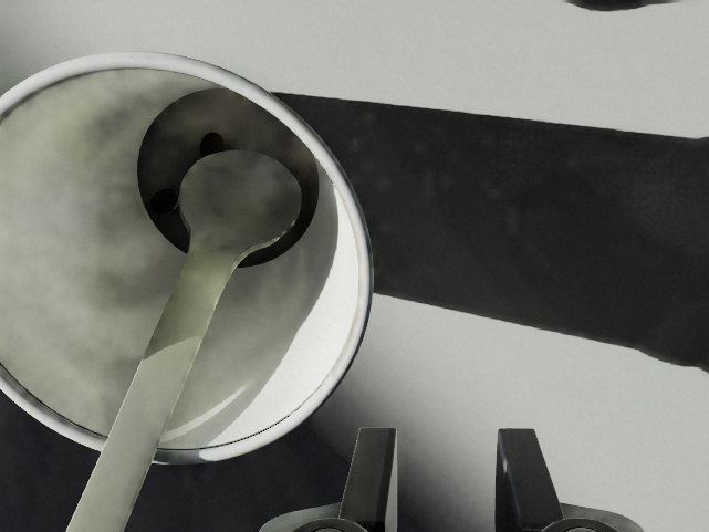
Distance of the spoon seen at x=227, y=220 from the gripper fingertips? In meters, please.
~0.130m

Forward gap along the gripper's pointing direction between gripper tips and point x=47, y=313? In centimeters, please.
~4.9cm

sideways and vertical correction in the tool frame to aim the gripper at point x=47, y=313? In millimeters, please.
95mm to the left; 20mm up

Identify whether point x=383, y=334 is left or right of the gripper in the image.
left

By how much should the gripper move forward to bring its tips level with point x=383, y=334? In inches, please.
~5.8in

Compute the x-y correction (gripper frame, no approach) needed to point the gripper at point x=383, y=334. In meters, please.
0.019m to the left; 0.013m down

